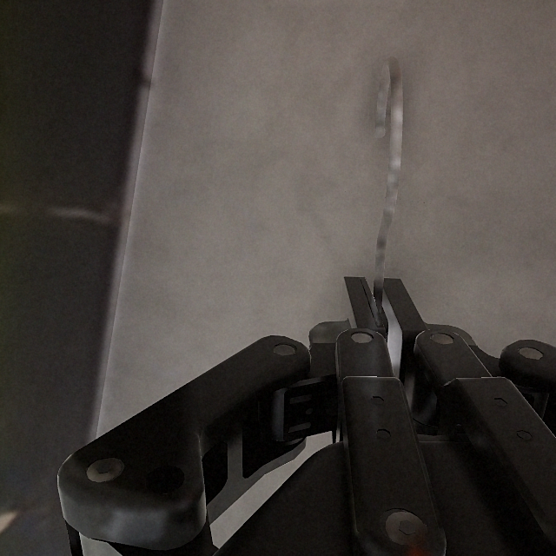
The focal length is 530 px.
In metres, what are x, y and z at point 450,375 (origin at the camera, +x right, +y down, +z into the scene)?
(0.036, 0.020, 0.110)

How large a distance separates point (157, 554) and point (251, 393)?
0.113 feet

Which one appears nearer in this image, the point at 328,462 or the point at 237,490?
the point at 328,462

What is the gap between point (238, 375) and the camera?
0.109 m

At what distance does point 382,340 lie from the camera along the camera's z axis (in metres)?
0.124

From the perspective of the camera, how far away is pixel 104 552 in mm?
83

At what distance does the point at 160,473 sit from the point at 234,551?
0.018 metres

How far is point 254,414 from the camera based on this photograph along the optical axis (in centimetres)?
12.9

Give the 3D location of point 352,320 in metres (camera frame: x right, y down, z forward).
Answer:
(0.020, 0.011, 0.143)

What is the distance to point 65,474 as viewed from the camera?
0.083 metres

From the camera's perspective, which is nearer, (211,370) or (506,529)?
(506,529)

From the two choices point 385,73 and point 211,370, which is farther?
point 385,73

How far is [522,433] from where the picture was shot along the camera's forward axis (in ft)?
0.289

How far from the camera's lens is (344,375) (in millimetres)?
110

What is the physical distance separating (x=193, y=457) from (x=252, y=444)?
1.53 inches

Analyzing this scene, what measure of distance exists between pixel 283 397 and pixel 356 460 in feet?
0.120

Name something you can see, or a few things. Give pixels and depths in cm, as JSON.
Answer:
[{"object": "curved hook", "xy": [388, 76], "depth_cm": 14.3}]

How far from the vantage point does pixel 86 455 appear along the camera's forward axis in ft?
0.285
